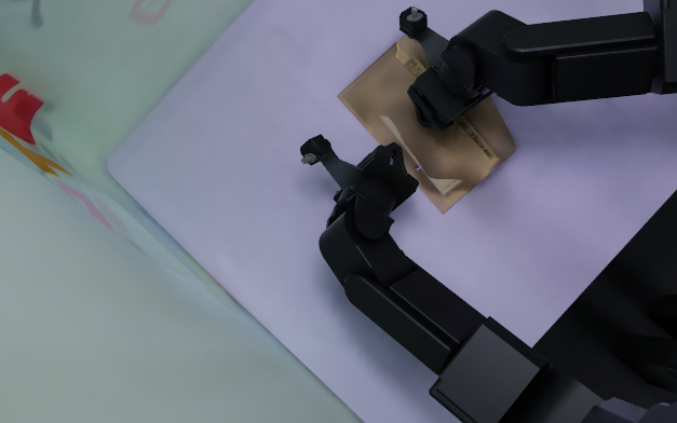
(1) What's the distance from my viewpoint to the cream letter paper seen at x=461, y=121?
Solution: Around 105.5 cm.
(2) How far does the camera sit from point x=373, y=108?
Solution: Around 108.0 cm.
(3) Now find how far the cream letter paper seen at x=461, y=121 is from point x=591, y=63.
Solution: Around 26.2 cm.
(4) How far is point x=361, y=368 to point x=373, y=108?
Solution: Around 34.4 cm.
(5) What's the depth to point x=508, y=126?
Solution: Around 105.8 cm.
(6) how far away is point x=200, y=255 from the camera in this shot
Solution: Around 109.3 cm.
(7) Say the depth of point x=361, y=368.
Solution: Around 104.5 cm.
